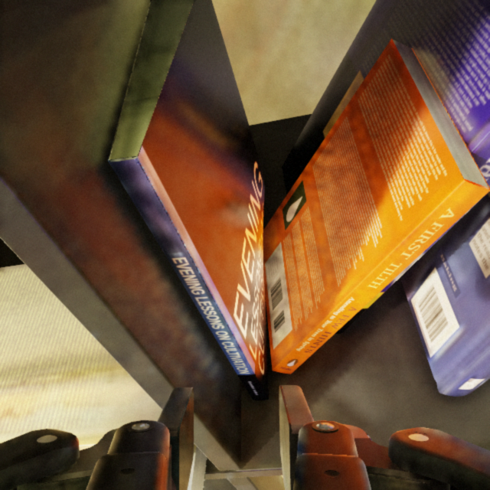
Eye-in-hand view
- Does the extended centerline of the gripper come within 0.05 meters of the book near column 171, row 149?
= no
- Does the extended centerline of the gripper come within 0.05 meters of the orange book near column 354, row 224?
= no
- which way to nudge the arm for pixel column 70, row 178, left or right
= left
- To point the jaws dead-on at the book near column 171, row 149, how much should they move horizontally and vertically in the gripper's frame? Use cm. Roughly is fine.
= 3 left; 10 up
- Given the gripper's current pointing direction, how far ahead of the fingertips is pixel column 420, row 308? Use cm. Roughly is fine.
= 20
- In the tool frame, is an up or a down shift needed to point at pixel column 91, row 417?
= down
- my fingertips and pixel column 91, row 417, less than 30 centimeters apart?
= yes
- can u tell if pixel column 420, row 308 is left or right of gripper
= right
